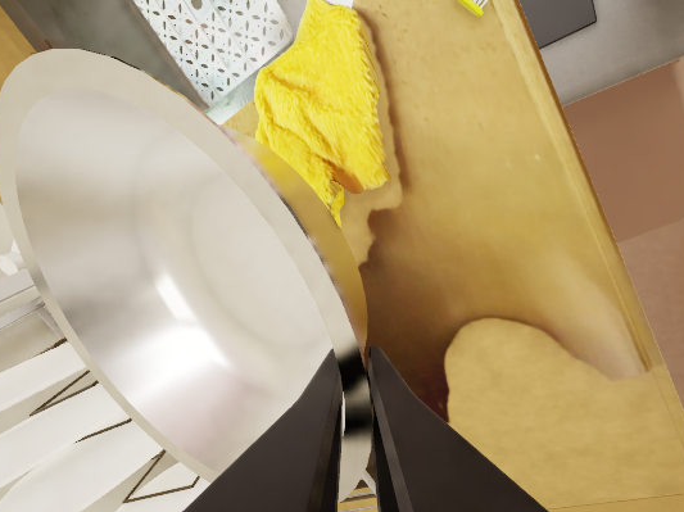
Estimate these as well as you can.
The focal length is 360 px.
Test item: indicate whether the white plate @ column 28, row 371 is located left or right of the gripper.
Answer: left
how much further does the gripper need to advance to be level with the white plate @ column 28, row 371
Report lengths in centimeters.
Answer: around 10.7 centimetres
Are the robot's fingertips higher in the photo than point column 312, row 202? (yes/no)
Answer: no
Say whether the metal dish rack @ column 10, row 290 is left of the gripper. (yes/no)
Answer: yes
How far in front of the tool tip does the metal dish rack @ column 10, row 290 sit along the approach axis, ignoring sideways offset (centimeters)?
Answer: around 10.1 centimetres
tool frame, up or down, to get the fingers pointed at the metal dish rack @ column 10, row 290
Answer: down
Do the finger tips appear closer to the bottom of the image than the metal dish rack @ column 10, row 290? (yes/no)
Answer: yes
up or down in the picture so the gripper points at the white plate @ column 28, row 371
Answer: down
